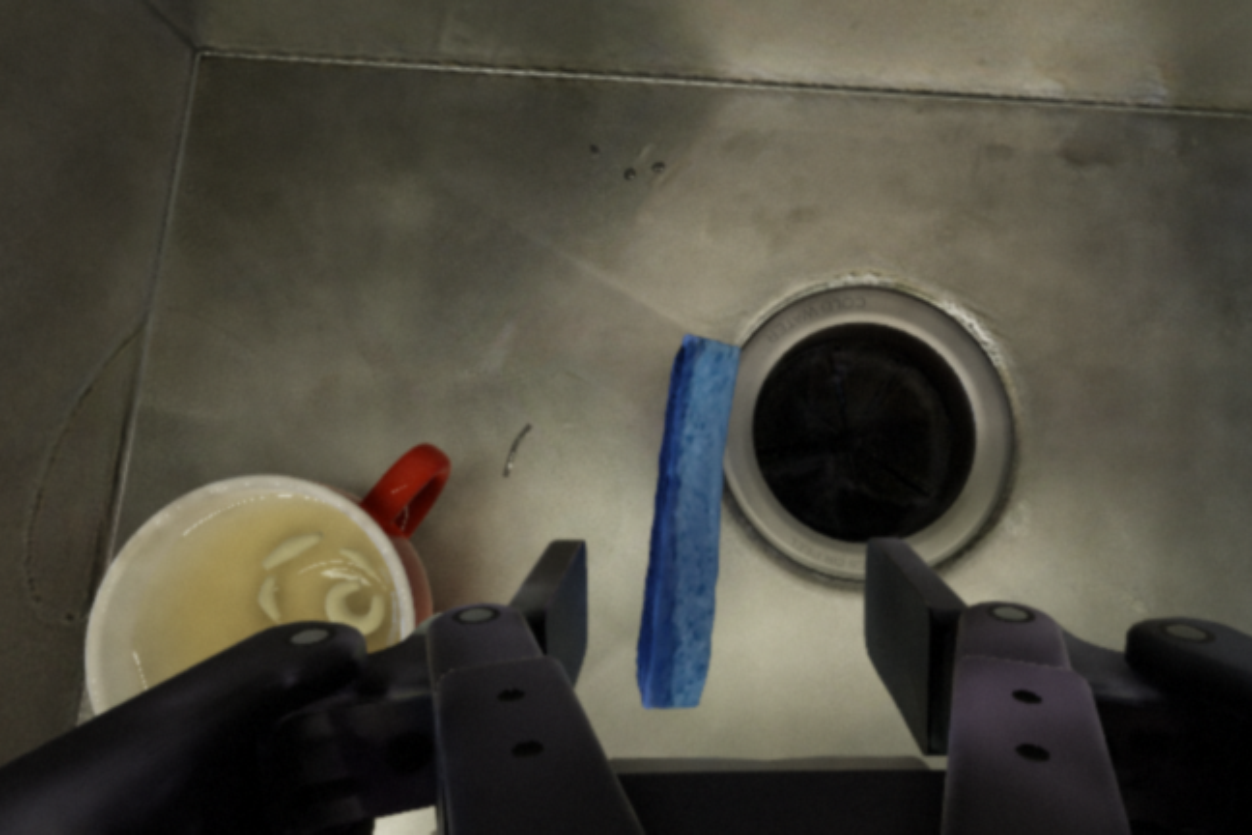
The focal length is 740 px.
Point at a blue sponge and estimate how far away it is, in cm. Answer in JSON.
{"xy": [690, 547], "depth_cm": 21.3}
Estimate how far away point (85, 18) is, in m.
0.249
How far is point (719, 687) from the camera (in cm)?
27.5
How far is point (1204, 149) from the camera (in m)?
0.296
